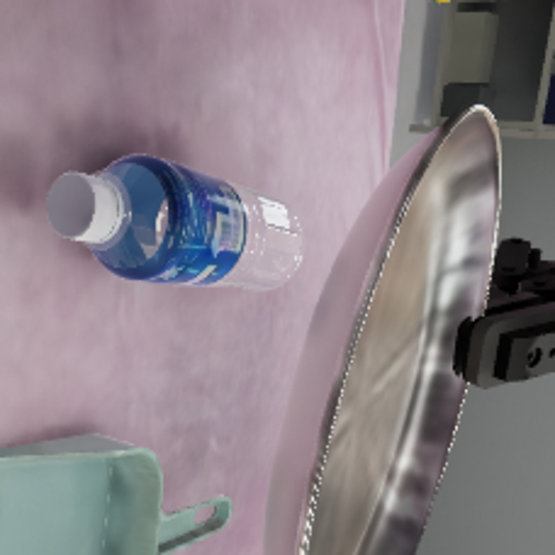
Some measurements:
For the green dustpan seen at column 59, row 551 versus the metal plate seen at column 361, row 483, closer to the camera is the metal plate.
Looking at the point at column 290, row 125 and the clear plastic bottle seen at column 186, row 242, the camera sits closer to the clear plastic bottle seen at column 186, row 242.
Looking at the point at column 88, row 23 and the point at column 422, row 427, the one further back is the point at column 88, row 23.
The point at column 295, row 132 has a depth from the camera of 0.599 m.
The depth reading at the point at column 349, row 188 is 0.728 m.
